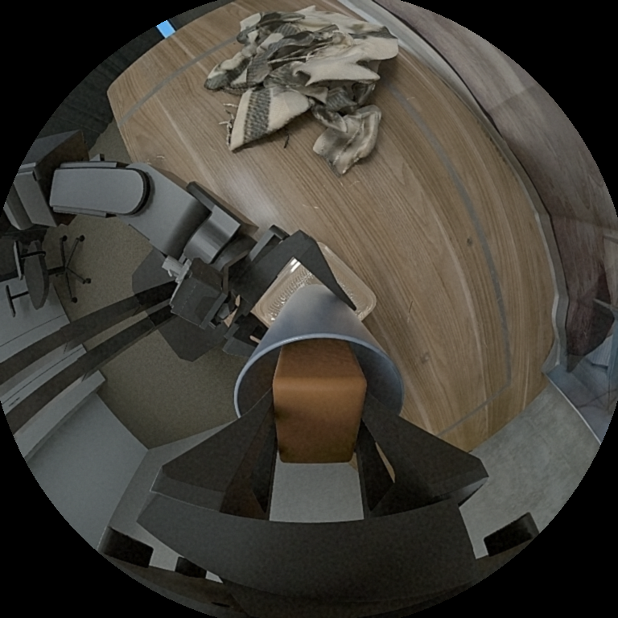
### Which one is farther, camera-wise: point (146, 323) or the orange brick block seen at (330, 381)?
point (146, 323)

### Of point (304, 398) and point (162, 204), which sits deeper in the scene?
point (162, 204)

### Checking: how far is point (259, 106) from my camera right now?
23.0 cm

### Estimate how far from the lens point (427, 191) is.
28.9 cm

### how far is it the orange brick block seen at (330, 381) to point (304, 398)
1.2 cm

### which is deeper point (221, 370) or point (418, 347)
point (221, 370)

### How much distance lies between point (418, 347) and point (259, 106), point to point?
48.4 cm

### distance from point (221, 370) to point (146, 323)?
84.9 cm

